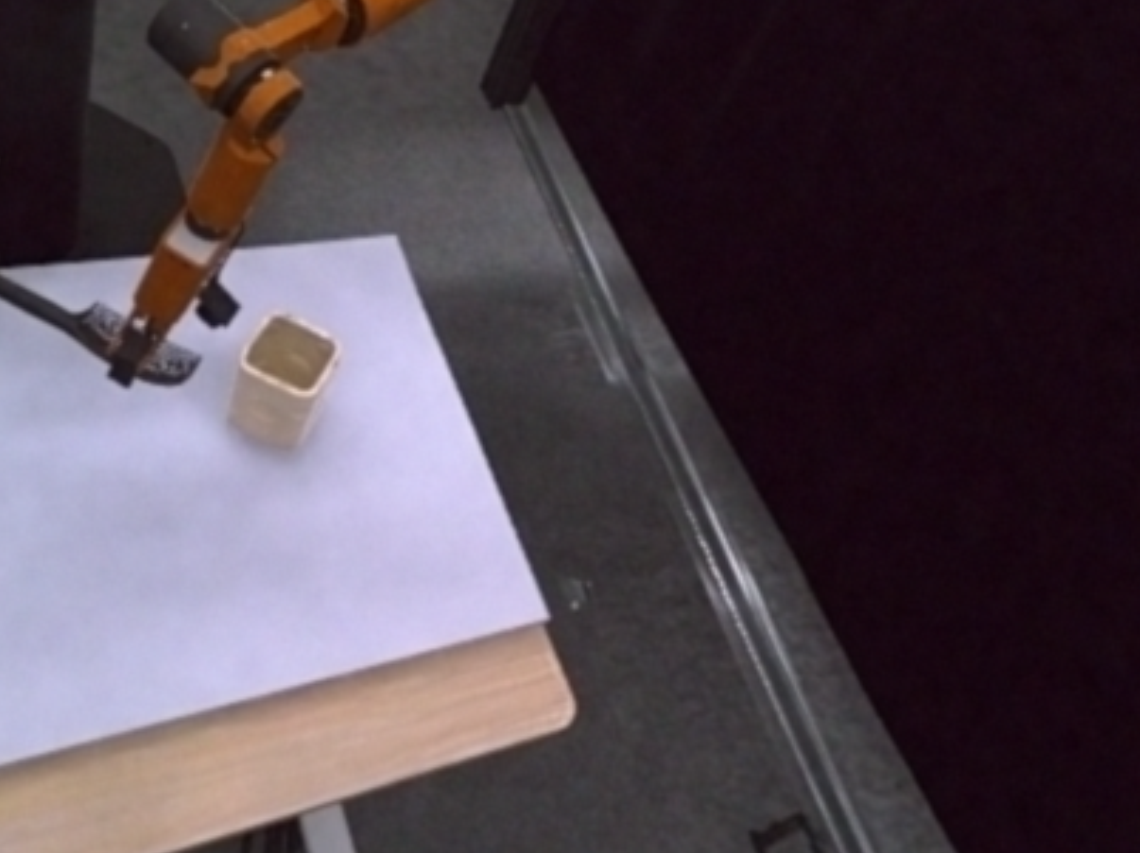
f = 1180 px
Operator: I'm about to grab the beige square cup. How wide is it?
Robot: 0.09 m
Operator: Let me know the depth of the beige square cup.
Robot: 1.20 m
